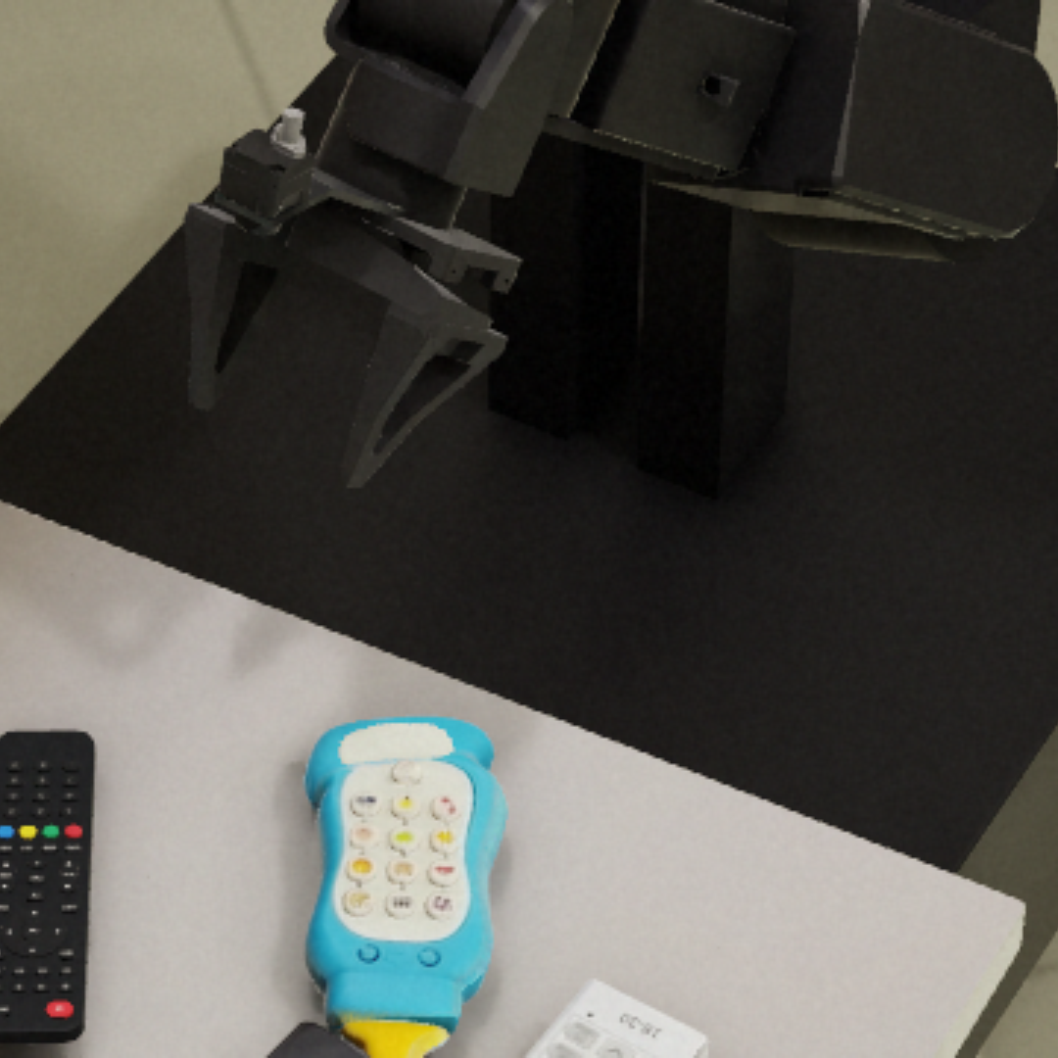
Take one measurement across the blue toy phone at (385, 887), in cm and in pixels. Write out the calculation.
Physical span ~ 6.3 cm
Edge pixels: (318, 887), (487, 887)
Apparent span = 487 - 318 = 169 px
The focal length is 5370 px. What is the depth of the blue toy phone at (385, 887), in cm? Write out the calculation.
Depth = focal length * physical span / apparent span = 5370 * 6.3 / 169 = 200.2 cm
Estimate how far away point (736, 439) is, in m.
2.924
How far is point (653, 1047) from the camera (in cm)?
194.6
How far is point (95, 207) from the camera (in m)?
3.488
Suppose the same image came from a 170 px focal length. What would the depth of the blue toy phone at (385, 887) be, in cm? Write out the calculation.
Depth = focal length * physical span / apparent span = 170 * 6.3 / 169 = 6.3 cm
